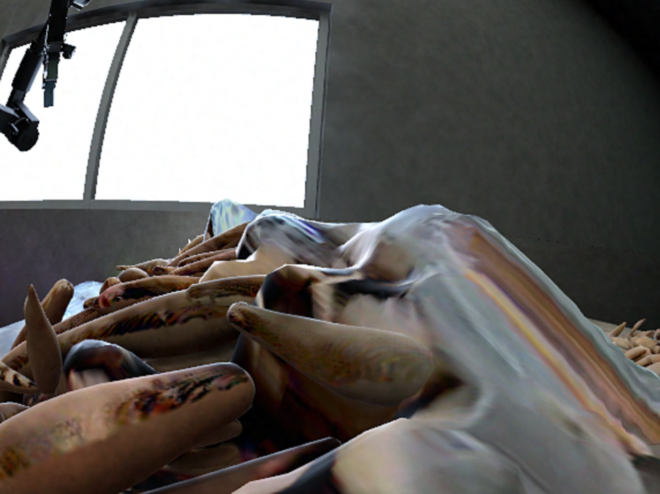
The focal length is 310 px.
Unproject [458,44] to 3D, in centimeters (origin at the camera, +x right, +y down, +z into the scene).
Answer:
(58.1, -92.1, 111.4)

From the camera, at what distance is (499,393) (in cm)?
7.5

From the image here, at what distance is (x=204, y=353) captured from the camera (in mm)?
118

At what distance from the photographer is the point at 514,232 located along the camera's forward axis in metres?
1.176

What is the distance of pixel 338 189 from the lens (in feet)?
3.341

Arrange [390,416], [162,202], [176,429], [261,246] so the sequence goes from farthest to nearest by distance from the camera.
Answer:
1. [162,202]
2. [261,246]
3. [390,416]
4. [176,429]

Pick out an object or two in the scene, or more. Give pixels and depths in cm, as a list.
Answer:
- sweet potato (184, 409): 6.3 cm

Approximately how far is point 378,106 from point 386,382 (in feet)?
3.671

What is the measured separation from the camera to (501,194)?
1156 millimetres

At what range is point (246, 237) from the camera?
18.0 centimetres

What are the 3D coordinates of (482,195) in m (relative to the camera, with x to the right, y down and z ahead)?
(0.615, -0.209, 1.136)

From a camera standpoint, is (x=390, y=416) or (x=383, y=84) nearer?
(x=390, y=416)

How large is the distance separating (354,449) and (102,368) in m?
0.098

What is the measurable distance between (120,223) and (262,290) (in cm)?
102.5

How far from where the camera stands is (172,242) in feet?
3.002

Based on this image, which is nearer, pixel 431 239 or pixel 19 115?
pixel 431 239

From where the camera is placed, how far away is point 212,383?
0.073m

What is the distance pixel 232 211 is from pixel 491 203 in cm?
113.3
